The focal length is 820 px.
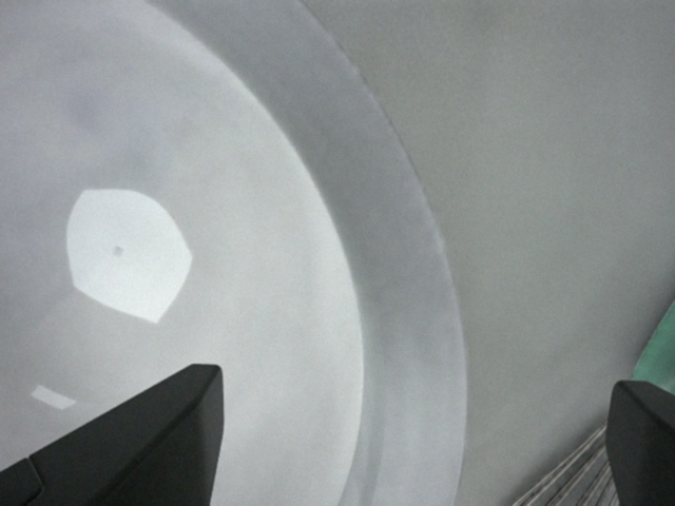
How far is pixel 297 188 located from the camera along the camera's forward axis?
9.68 inches

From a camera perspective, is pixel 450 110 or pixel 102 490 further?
pixel 450 110

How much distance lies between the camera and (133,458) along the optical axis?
78 mm

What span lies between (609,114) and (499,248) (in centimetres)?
5.5

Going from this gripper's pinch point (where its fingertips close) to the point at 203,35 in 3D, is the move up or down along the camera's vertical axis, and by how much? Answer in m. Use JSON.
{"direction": "up", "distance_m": 0.059}

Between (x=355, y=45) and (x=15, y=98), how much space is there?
10.9 cm

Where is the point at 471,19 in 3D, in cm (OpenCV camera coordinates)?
(4.2, -7.3, 25.6)

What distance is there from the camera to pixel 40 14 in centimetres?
22.7

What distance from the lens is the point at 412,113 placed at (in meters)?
0.266

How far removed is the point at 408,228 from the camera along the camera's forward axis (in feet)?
0.469

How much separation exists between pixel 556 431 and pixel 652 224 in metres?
0.080

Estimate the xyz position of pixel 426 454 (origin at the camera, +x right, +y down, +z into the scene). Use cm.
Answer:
(1.7, 3.8, 15.5)

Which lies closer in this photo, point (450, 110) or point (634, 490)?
point (634, 490)

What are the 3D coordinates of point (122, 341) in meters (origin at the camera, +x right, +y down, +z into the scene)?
(-0.075, 0.031, 0.288)

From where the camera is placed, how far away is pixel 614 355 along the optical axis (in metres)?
0.281

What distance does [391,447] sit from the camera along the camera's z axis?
158mm

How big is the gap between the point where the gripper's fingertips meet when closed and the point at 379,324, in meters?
0.041

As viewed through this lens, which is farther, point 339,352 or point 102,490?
point 339,352

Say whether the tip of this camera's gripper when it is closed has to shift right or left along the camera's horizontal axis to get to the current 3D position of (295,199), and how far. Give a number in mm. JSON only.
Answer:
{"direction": "left", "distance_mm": 23}

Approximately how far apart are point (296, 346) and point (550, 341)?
0.291 feet

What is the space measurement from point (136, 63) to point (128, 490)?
0.637 ft

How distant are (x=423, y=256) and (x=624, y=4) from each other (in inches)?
5.93

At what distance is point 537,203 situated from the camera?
0.886 feet

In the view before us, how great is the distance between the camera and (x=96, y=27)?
0.234m

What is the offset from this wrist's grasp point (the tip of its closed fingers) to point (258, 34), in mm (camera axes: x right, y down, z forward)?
(-24, -58, 25)

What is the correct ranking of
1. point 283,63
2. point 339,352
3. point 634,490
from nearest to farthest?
point 634,490
point 283,63
point 339,352

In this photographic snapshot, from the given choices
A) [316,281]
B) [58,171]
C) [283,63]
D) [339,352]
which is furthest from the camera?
[58,171]
